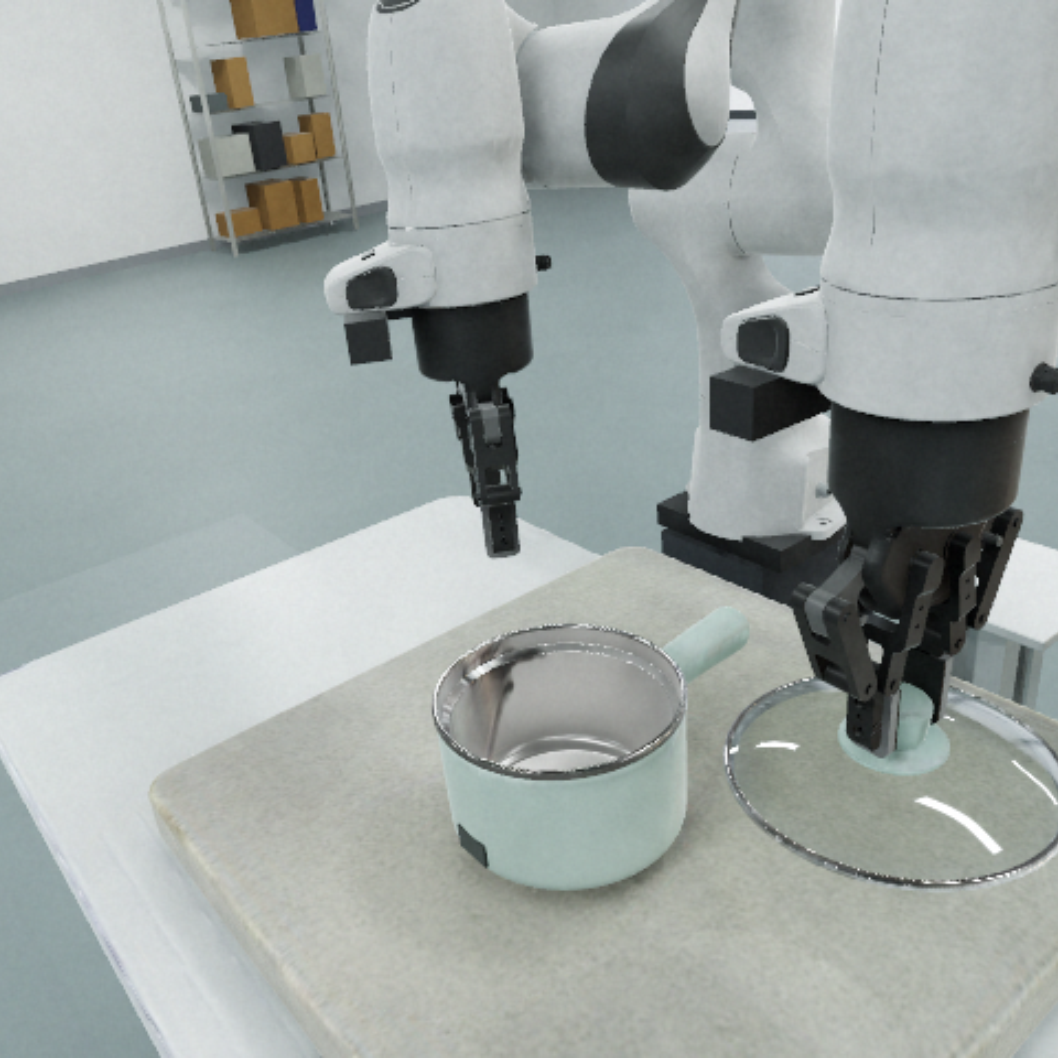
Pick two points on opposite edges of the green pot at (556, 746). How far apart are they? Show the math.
Physical size ≈ 17.4 cm
Edge pixels: (586, 624), (612, 883)
Size in the image = √((612 − 586)² + (883 − 624)²) = 260 px
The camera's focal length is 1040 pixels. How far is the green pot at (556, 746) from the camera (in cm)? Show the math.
Distance from the camera = focal length × physical size / size in the image = 1040 × 17.4 / 260 = 69.6 cm
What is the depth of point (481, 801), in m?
0.61
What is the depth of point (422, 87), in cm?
56.8
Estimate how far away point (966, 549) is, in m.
0.44
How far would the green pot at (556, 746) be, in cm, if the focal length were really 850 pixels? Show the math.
Distance from the camera = focal length × physical size / size in the image = 850 × 17.4 / 260 = 56.9 cm
